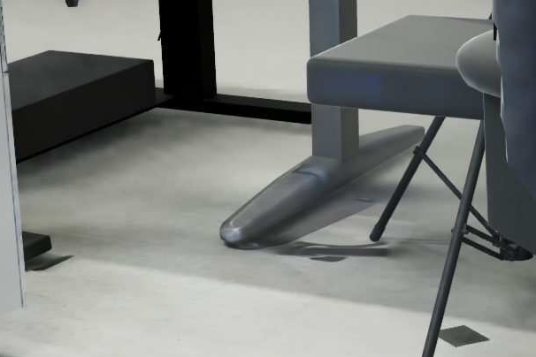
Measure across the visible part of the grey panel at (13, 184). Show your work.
True size ≈ 29.9 cm
Edge pixels: (4, 72), (24, 306)
Apparent size = √((24 − 4)² + (306 − 72)²) = 235 px
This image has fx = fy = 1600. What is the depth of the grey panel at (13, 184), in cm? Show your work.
Distance = focal length × true size ÷ apparent size = 1600 × 29.9 ÷ 235 = 203.6 cm
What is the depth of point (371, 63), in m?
1.258
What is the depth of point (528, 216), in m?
1.098
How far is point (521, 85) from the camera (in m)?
0.929
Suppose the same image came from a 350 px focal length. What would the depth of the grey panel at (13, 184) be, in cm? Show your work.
Distance = focal length × true size ÷ apparent size = 350 × 29.9 ÷ 235 = 44.5 cm
